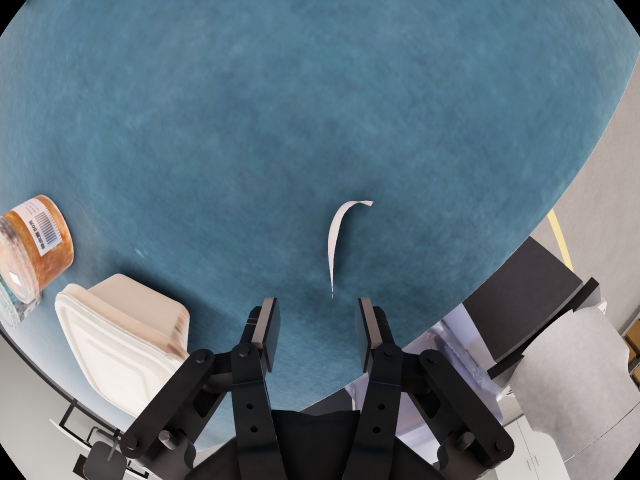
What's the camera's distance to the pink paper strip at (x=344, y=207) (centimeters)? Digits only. 14.7
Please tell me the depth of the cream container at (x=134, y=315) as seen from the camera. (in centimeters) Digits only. 15.0
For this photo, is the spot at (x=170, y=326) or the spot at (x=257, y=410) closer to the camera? spot at (x=257, y=410)
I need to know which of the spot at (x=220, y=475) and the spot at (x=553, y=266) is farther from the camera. spot at (x=553, y=266)
